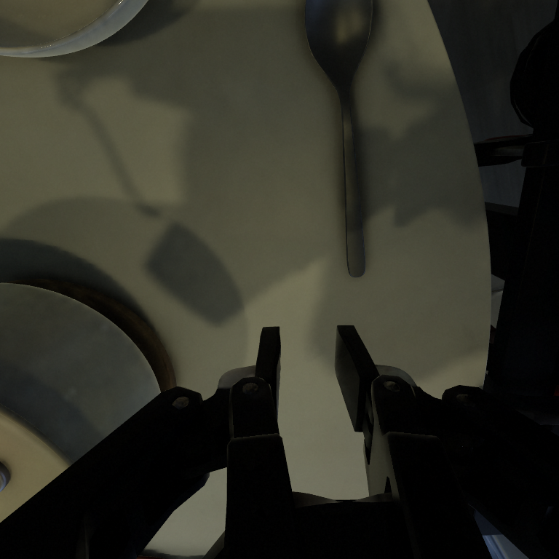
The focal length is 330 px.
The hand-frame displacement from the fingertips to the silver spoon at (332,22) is 2.0 cm right, 15.1 cm up and 10.8 cm forward.
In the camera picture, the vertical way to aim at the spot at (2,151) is up.
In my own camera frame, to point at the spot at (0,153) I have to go up.
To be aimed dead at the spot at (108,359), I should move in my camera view down.
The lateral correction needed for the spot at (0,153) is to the left.
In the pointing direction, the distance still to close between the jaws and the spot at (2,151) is 11.1 cm.
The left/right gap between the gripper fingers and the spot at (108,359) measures 11.5 cm left.
